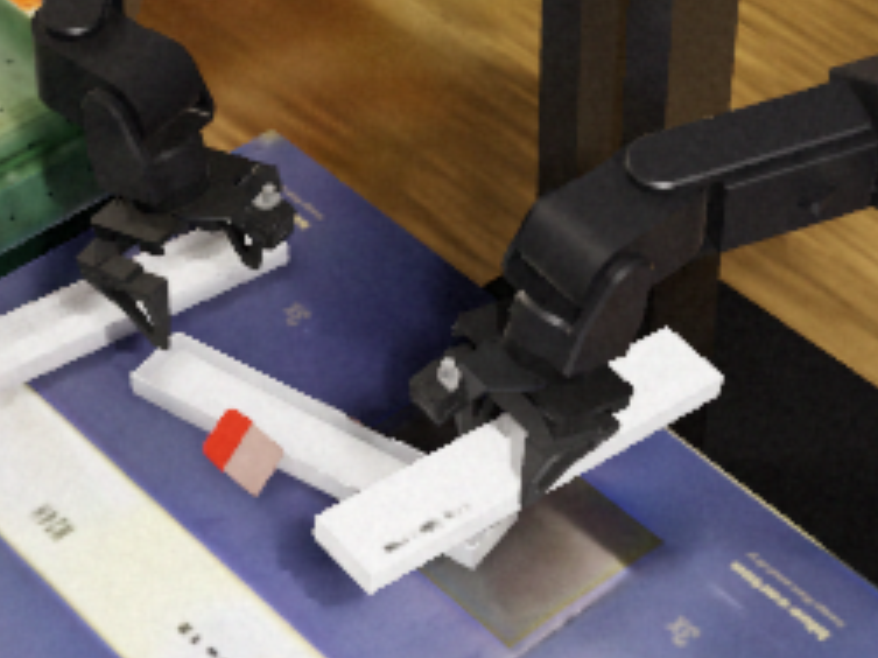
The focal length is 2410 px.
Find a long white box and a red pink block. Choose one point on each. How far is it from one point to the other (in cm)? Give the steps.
Long white box: at (411, 505), depth ≈ 147.6 cm
Red pink block: at (246, 439), depth ≈ 169.1 cm
Difference across the image ≈ 11.5 cm
Depth difference = 169.1 - 147.6 = 21.5 cm
Straight-line distance = sqrt(difference across the image^2 + depth difference^2) = sqrt(11.5^2 + 21.5^2) = 24.4 cm
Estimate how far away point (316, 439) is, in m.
1.719
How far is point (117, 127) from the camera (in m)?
1.561
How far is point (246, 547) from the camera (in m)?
1.647
